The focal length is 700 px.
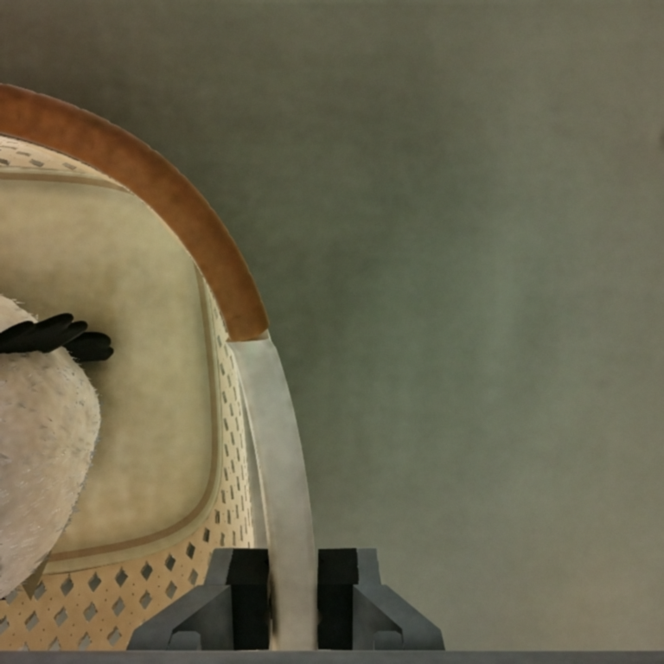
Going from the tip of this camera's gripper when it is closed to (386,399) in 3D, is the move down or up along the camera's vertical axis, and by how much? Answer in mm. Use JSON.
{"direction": "up", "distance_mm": 30}

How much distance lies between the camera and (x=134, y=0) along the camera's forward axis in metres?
0.274

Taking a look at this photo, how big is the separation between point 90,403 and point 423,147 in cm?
16.6

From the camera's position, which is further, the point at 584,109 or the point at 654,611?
the point at 654,611

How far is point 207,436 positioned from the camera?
32.2 centimetres

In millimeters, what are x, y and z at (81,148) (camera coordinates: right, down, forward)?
(-50, -37, 140)

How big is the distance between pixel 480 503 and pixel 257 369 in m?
0.214

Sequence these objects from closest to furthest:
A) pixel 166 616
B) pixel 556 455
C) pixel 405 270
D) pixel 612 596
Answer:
pixel 166 616, pixel 405 270, pixel 556 455, pixel 612 596

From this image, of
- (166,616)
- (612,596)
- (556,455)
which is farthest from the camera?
(612,596)

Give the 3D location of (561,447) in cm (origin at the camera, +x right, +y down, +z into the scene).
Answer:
(10.8, 5.4, 32.9)

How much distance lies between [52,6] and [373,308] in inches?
6.96

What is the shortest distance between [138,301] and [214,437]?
0.071 m

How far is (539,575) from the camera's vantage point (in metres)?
0.348

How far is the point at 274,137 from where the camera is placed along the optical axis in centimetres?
28.8

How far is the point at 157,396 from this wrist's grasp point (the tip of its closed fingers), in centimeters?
15.3

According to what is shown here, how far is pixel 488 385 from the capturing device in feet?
1.049

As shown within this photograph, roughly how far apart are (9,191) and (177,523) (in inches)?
6.52

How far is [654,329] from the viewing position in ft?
1.026

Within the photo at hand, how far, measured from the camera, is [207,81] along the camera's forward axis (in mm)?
282

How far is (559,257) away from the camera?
0.303 metres

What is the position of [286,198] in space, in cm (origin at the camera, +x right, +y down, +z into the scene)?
(-1.9, -5.6, 29.5)

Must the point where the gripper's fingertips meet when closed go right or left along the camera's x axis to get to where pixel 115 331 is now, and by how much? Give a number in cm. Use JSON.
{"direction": "left", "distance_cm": 8.4}

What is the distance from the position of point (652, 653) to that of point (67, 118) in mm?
149

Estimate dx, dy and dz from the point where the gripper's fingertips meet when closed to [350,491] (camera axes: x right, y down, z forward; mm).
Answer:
(18, 16, 156)

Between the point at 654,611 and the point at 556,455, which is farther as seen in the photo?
the point at 654,611

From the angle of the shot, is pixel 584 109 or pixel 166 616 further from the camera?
pixel 584 109

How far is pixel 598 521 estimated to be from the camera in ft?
1.116
